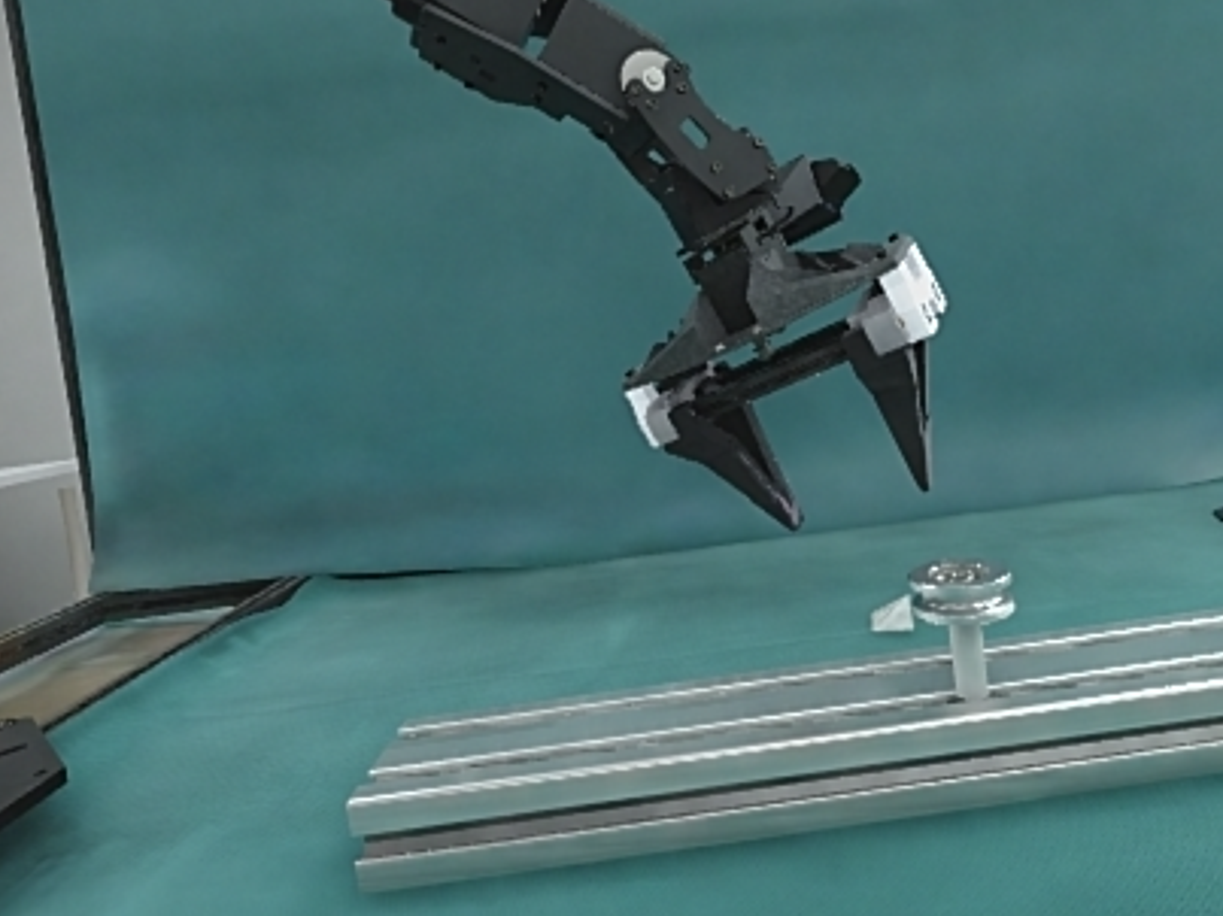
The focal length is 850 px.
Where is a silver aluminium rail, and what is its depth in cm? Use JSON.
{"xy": [951, 732], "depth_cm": 26.4}
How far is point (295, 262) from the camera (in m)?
0.664
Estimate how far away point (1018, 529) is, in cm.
58.6
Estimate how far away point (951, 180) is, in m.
0.671
